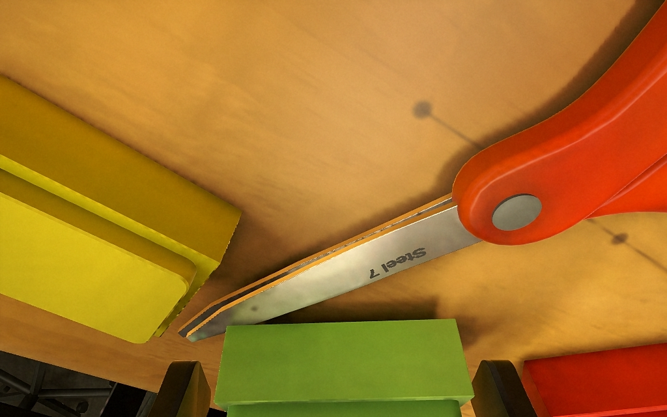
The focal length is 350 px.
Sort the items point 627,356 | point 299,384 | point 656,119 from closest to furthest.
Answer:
point 656,119, point 299,384, point 627,356

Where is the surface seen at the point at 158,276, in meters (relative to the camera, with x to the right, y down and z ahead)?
(-0.033, 0.013, 0.066)

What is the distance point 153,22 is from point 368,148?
0.047 m

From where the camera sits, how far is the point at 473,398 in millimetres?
105

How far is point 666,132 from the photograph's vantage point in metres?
0.062

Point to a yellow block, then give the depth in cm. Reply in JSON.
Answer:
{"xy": [139, 225], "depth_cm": 6.5}

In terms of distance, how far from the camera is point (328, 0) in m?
0.061

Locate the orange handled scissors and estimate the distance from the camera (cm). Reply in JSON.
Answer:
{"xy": [556, 156], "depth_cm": 6.5}

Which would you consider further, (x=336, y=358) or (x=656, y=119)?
(x=336, y=358)

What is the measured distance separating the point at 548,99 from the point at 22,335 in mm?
167

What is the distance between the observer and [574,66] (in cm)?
6.7

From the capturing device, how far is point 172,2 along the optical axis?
62mm

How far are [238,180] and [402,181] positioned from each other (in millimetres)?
39

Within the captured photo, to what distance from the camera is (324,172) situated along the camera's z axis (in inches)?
3.19

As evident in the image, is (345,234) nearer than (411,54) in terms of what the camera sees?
No

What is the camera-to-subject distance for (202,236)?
73mm

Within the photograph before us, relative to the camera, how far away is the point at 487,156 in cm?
7.1

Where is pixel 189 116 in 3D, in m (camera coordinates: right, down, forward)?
(-0.030, -0.019, 0.073)

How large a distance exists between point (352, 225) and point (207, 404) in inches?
2.78
